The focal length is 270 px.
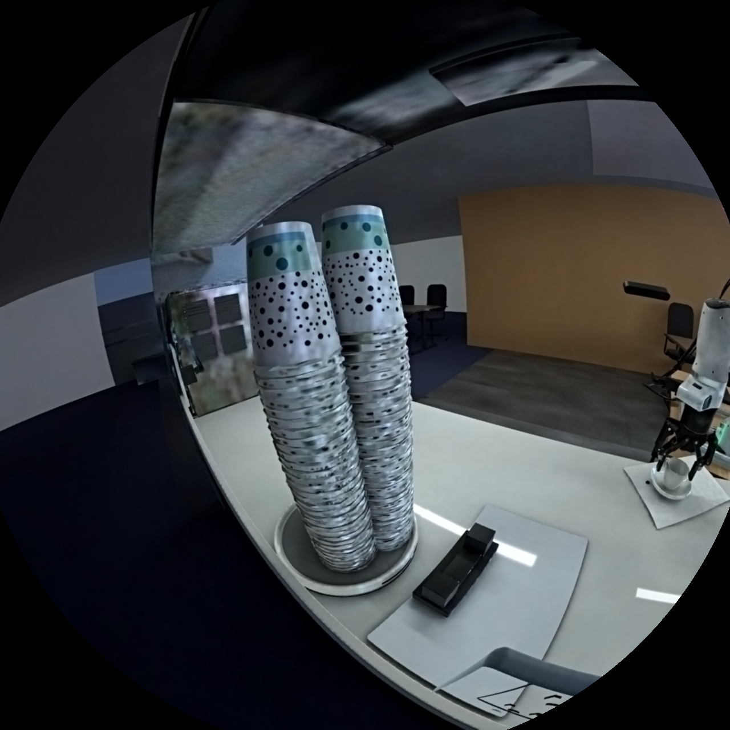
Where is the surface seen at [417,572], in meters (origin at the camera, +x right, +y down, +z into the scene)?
(0.074, 0.294, 0.299)

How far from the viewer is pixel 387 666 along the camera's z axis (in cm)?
12.1

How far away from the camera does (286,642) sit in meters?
0.648

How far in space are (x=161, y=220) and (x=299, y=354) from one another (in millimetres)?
556

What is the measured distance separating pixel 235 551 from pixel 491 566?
143.3 cm

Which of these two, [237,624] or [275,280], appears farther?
[237,624]

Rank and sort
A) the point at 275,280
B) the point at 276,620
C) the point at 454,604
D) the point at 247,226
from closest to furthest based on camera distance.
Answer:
the point at 275,280 → the point at 454,604 → the point at 247,226 → the point at 276,620

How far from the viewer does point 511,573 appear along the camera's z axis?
0.255m

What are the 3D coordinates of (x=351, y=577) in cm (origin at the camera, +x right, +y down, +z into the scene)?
(-1.8, 28.6, 28.5)

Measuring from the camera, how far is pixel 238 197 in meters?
0.446

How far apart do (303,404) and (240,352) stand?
2.732ft

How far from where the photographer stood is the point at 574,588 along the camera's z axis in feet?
0.629

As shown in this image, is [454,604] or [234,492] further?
[234,492]

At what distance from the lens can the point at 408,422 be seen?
0.950 ft

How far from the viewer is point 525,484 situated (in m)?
0.424

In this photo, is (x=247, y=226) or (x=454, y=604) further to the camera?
(x=247, y=226)

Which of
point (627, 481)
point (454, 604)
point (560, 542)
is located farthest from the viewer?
point (627, 481)

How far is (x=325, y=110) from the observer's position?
0.220 meters

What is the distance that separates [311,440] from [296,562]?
24.0 centimetres

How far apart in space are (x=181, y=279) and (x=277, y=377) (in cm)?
132.5

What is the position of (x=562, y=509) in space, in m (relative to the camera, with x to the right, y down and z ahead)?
(0.349, 0.255, 0.339)

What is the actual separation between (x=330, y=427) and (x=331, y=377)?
46mm

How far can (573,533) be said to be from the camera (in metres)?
0.283
